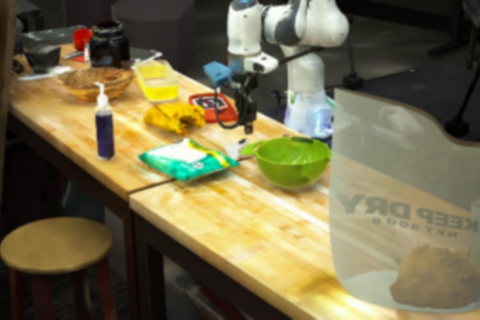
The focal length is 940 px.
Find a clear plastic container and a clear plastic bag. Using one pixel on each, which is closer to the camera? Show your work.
Clear plastic container: pixel (155, 87), depth ≈ 295.1 cm
Clear plastic bag: pixel (419, 255), depth ≈ 180.7 cm
Depths: 180.7 < 295.1
Closer to the camera: clear plastic bag
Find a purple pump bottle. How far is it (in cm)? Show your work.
Pixel: (108, 136)
Opposite edges: (101, 83), (107, 159)
Span in the image = √((107 − 101)² + (159 − 83)²) = 76 px
True span ≈ 21.3 cm
Distance = focal length × true span / span in the image = 940 × 21.3 / 76 = 263.4 cm
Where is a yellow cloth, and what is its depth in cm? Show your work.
Pixel: (166, 119)
Opposite edges: (146, 111), (205, 124)
Span in the image = √((205 − 146)² + (124 − 111)²) = 60 px
True span ≈ 17.8 cm
Distance = focal length × true span / span in the image = 940 × 17.8 / 60 = 278.9 cm
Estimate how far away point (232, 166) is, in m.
2.456
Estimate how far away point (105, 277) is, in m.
2.783
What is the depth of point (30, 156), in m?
3.840
